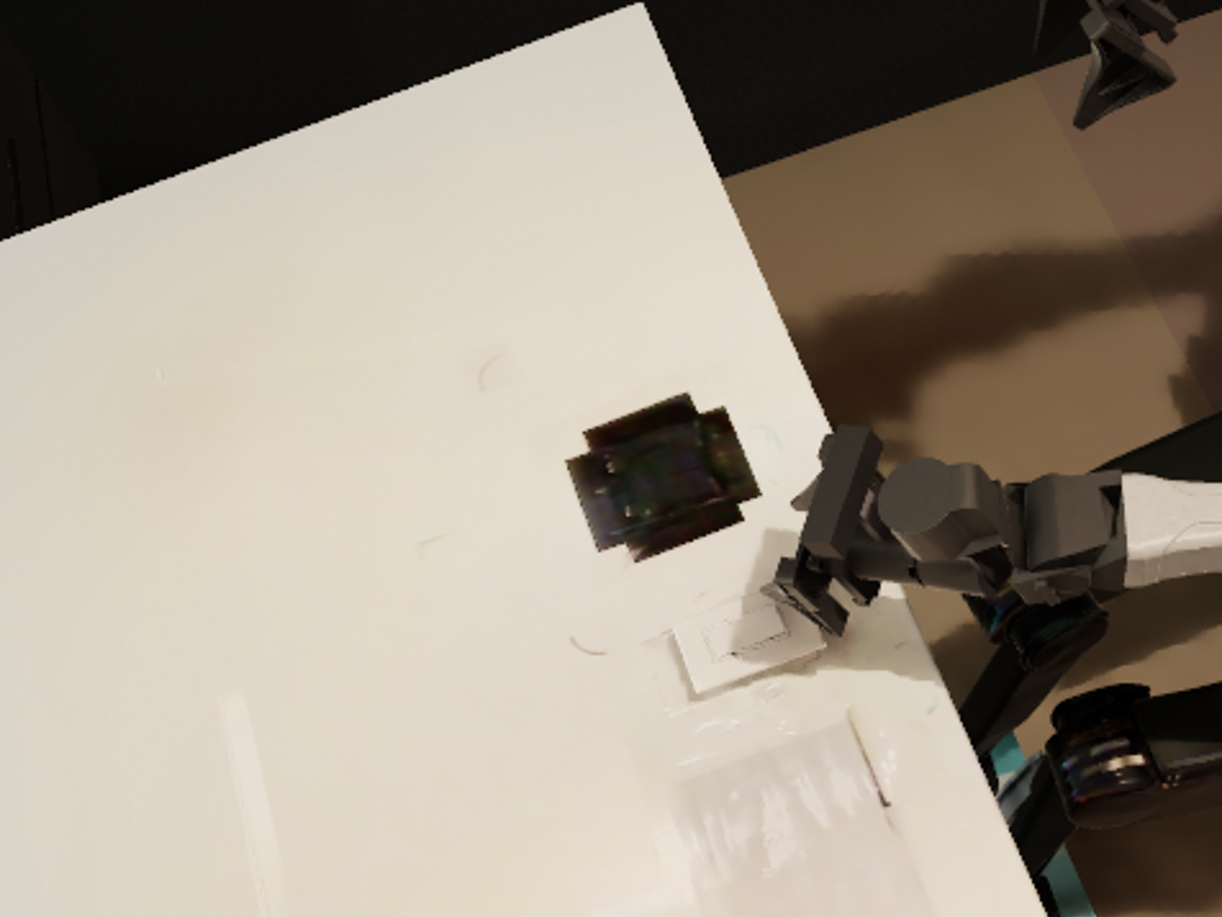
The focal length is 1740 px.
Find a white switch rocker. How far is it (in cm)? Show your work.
Position in the image: (722, 640)
Opposite edges: (711, 646), (780, 618)
Apparent size = √((780 − 711)² + (646 − 618)²) = 74 px
True size ≈ 5.9 cm
Depth = focal length × true size ÷ apparent size = 1740 × 5.9 ÷ 74 = 138.7 cm
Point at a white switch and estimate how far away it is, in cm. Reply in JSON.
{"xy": [807, 635], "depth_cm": 138.8}
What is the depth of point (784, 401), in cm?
152.8
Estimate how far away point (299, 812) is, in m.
1.44
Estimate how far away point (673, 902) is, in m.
1.34
